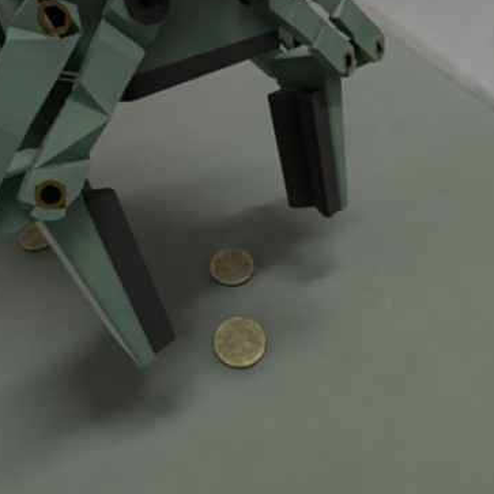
> Measured side to side, is the gold coin at column 236, row 334 larger than 0.41 inches?
yep
